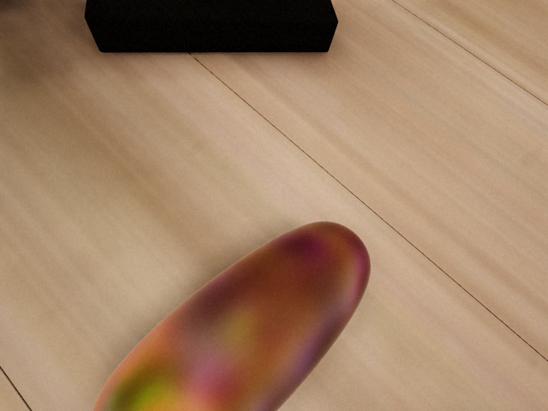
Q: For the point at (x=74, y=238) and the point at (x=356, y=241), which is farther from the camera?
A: the point at (x=74, y=238)
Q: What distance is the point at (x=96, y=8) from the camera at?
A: 6.1 inches
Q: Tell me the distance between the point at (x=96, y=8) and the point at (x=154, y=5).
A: 1.1 inches
